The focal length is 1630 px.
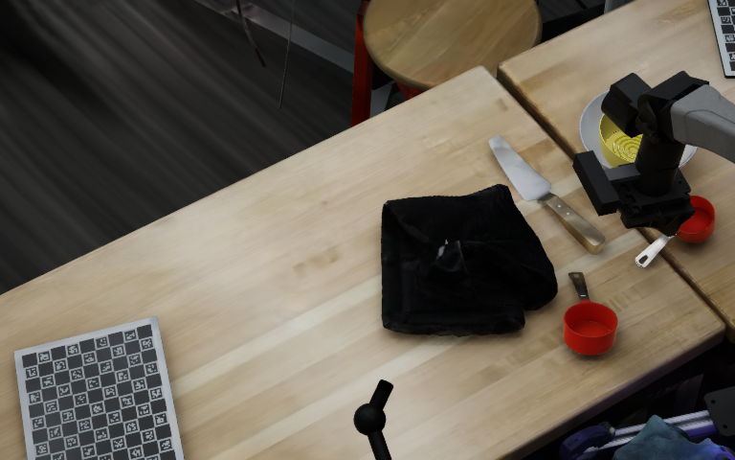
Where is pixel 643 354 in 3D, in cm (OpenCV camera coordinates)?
(37.8, 17.0, 222.4)

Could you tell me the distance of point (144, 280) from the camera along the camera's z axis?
2319mm

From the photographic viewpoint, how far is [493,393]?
7.189ft

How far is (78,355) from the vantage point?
2213 mm

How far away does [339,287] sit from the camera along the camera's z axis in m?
2.31

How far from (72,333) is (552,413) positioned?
0.67m

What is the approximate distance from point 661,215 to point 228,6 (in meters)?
1.89

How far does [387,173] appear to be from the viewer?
2430mm

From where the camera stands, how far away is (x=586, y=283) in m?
2.30

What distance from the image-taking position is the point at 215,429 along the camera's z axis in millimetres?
2166

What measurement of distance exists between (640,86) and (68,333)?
2.801 feet

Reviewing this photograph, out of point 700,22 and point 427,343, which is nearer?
point 427,343

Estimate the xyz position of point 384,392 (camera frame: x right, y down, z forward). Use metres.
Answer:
(0.017, 0.166, 1.661)

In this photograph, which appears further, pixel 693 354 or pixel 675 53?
pixel 675 53

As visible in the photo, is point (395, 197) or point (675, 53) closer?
point (395, 197)

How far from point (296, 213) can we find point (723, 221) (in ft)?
2.04

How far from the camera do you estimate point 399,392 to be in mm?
2196
